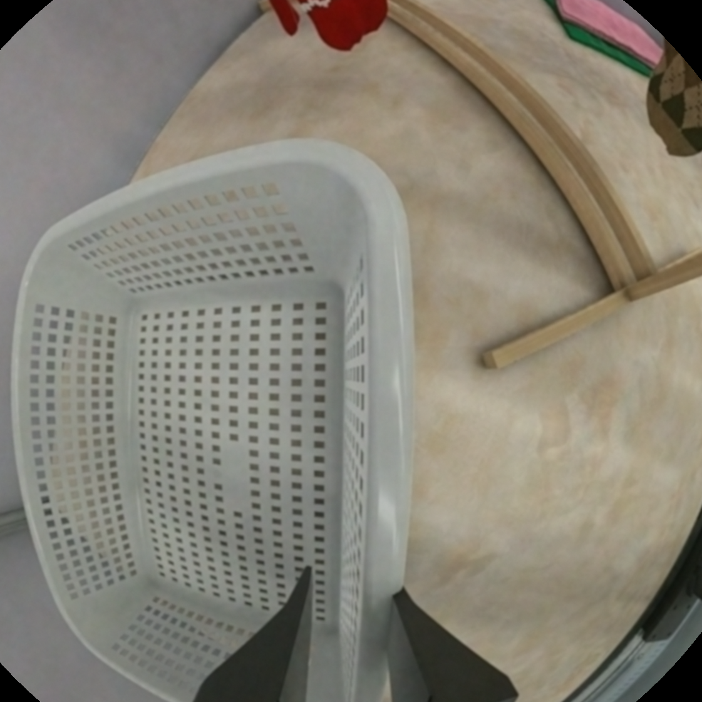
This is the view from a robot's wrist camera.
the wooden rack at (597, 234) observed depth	174 mm.
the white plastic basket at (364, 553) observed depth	95 mm.
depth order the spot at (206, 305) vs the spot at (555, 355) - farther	The spot at (206, 305).
